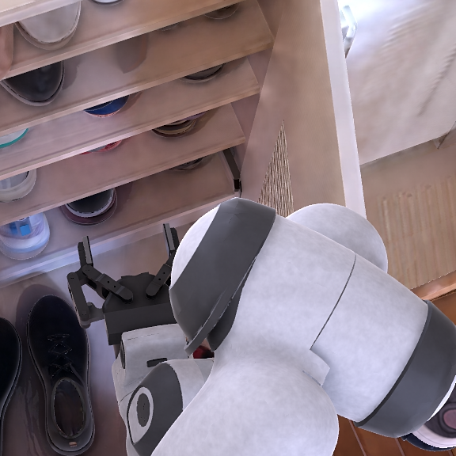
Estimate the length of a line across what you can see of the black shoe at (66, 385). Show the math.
Real span ≈ 25.3 cm
Edges: (48, 294), (80, 453)
Span in the image = √((80 - 48)² + (453 - 294)²) = 162 px
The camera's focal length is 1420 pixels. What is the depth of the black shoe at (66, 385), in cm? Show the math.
Depth = focal length × real span / span in the image = 1420 × 25.3 / 162 = 221.8 cm
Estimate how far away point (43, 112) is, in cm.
169.0
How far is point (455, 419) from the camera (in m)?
1.397
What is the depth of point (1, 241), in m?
2.175
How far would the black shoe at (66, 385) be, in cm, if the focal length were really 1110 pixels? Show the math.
Depth = focal length × real span / span in the image = 1110 × 25.3 / 162 = 173.4 cm
